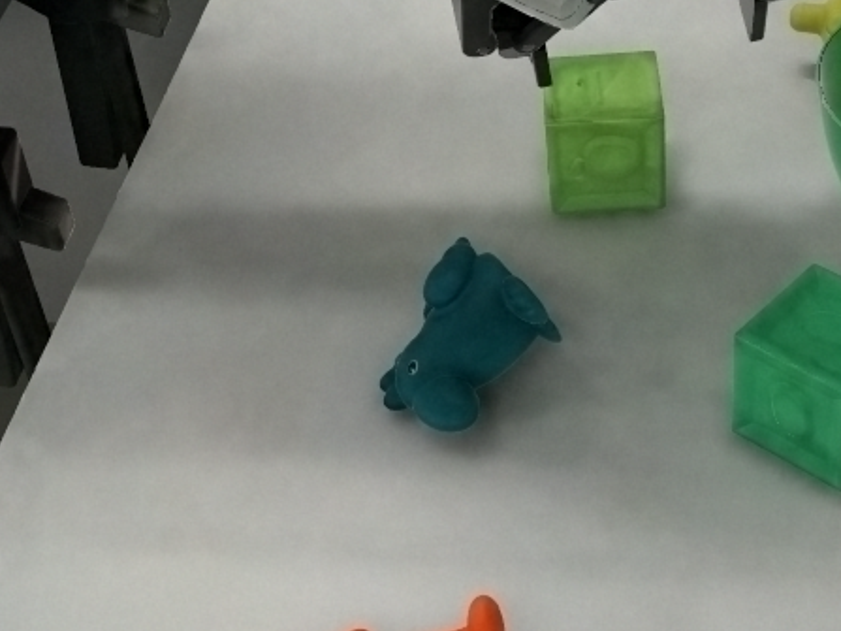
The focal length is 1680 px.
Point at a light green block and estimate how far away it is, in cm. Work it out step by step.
Position in the image: (614, 151)
Opposite edges: (599, 54), (610, 210)
Apparent size = √((610 − 599)² + (210 − 54)²) = 156 px
Real size ≈ 7.3 cm
Distance from the camera = focal length × real size ÷ apparent size = 1680 × 7.3 ÷ 156 = 78.6 cm
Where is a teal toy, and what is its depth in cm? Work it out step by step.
Position in the image: (482, 294)
Opposite edges: (389, 410), (521, 278)
Apparent size = √((521 − 389)² + (410 − 278)²) = 187 px
Real size ≈ 7.9 cm
Distance from the camera = focal length × real size ÷ apparent size = 1680 × 7.9 ÷ 187 = 71.0 cm
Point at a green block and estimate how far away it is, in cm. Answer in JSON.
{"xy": [836, 400], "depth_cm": 62.0}
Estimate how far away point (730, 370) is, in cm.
70.0
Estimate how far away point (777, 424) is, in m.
0.653
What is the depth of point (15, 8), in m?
1.607
